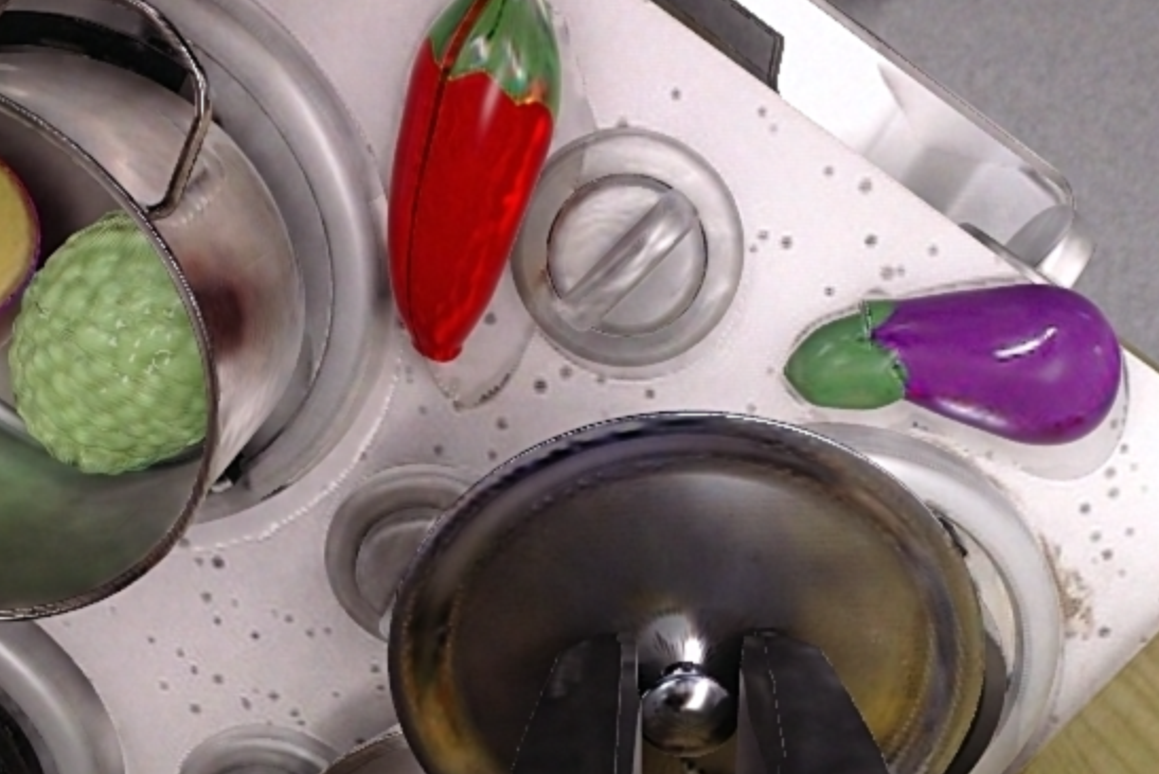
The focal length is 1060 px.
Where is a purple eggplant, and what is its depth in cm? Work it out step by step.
Location: (1009, 348)
Edges: (786, 364), (1120, 364)
Apparent span = 1120 − 786 = 334 px
Physical span ≈ 7.5 cm
Distance = focal length × physical span ÷ apparent span = 1060 × 7.5 ÷ 334 = 23.8 cm
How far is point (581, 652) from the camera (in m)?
0.165
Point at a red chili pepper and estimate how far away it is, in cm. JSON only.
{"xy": [399, 257], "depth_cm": 22.2}
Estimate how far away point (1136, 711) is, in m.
0.284
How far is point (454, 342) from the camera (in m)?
0.235
